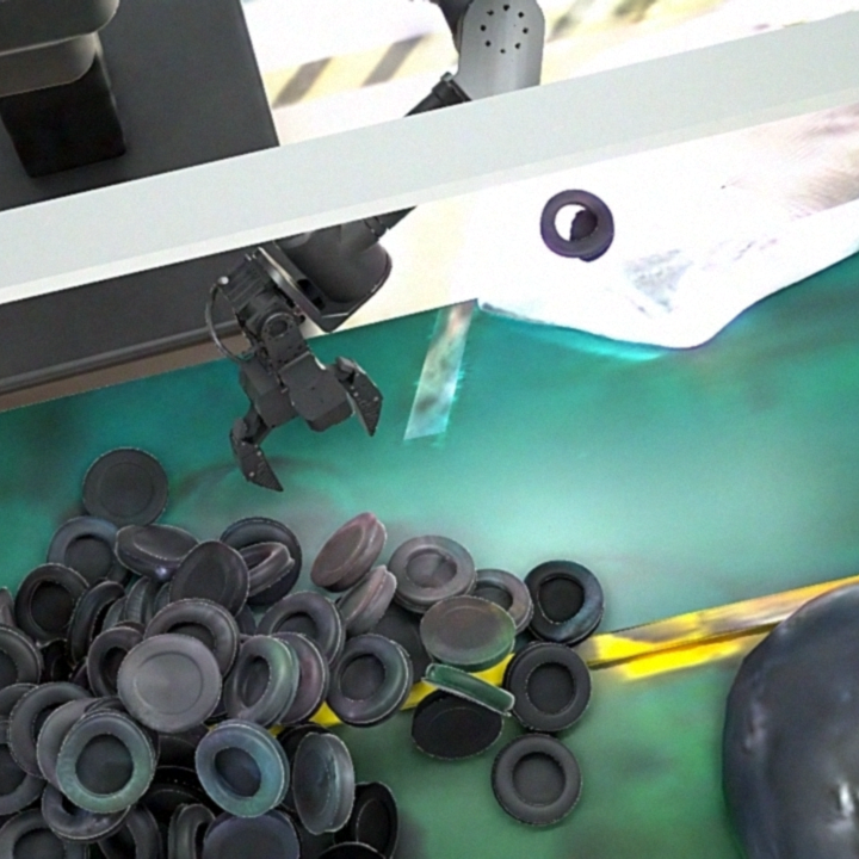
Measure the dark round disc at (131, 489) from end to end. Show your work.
Actual span ≈ 9.5 cm
Edges: (88, 470), (165, 505)
Span in the image = √((165 − 88)² + (505 − 470)²) = 85 px
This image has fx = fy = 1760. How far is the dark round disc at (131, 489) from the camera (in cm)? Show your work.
Distance from the camera = focal length × actual span ÷ span in the image = 1760 × 9.5 ÷ 85 = 196.7 cm
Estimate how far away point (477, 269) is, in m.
2.049
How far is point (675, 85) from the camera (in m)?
1.100
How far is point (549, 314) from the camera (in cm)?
195.9
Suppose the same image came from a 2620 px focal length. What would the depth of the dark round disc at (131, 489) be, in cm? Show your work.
Distance from the camera = focal length × actual span ÷ span in the image = 2620 × 9.5 ÷ 85 = 292.8 cm
